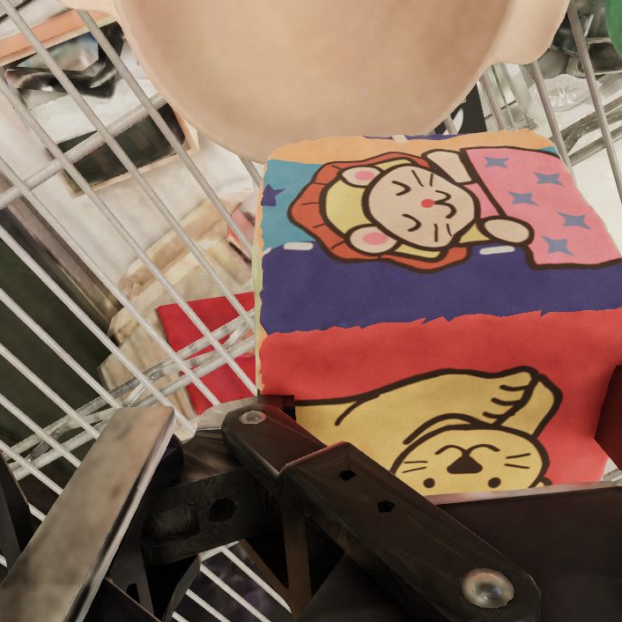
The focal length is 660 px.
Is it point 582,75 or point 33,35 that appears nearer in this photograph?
point 33,35

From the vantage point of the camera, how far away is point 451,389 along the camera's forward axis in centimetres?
13.1

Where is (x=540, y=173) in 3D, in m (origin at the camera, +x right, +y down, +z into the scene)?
(0.056, -0.034, 0.162)

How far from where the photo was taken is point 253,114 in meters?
0.242

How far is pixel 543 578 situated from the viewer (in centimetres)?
7.8

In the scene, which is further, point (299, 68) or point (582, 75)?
point (582, 75)

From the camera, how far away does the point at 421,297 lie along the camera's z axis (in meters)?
0.125

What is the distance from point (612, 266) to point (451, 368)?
0.039 m

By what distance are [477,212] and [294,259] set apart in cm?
4.3

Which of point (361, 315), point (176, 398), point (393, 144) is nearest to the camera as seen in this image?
point (361, 315)

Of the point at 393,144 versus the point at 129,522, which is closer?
the point at 129,522

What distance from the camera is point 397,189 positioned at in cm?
15.4

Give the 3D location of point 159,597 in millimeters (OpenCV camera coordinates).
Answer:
(-25, 48, 107)

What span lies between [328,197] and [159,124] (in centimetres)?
13.5

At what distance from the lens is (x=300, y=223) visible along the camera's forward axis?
14.4 centimetres

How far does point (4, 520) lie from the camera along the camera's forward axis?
0.304 ft

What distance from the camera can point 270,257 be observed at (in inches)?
5.43

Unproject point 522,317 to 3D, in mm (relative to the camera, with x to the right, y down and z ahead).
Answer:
(39, 1, 121)

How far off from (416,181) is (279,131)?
3.82 inches

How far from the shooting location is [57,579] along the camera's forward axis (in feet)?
0.247

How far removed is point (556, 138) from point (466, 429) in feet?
0.636

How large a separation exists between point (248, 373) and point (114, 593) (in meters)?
0.455

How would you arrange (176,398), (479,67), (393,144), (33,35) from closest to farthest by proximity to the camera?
1. (393,144)
2. (479,67)
3. (33,35)
4. (176,398)
